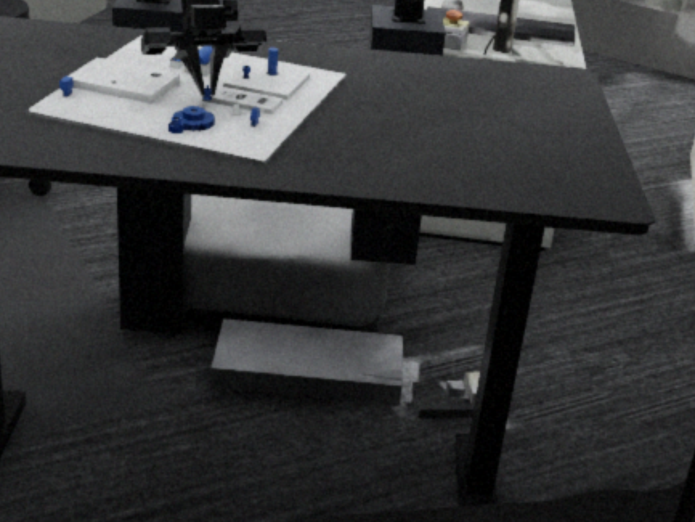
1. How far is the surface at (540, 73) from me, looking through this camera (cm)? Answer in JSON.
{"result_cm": 202}
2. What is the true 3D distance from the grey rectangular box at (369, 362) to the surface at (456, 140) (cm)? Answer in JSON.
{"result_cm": 79}
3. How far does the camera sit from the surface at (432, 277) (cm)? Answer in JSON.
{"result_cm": 284}
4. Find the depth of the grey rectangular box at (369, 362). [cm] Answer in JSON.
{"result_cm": 240}
